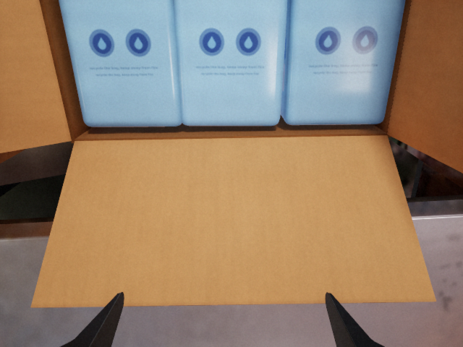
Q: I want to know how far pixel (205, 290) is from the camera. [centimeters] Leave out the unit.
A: 20.5
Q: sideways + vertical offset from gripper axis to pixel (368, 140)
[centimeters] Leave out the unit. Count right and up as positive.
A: 11.3, 2.4
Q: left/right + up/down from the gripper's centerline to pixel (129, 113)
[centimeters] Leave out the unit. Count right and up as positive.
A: -8.0, 4.4
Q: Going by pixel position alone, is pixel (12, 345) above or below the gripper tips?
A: below
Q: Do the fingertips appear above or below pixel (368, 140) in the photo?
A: below
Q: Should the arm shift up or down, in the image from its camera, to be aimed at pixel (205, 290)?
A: down
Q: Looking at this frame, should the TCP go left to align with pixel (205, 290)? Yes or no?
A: yes
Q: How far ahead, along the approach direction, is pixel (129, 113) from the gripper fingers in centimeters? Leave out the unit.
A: 14.5
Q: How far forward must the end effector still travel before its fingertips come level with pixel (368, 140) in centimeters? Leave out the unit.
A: 13.4
